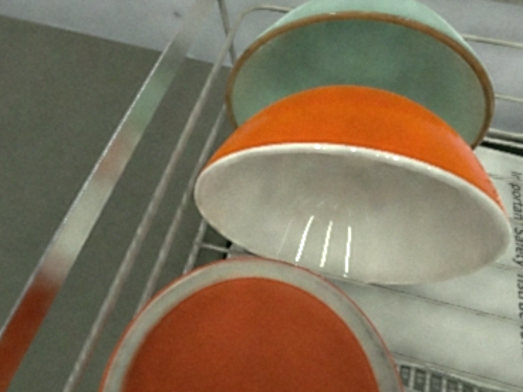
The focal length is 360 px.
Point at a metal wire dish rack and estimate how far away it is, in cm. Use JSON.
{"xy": [16, 334], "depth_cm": 9.2}
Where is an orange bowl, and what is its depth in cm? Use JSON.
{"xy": [411, 178], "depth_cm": 16.8}
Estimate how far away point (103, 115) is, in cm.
28.2
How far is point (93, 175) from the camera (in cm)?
11.2
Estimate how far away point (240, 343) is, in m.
0.074
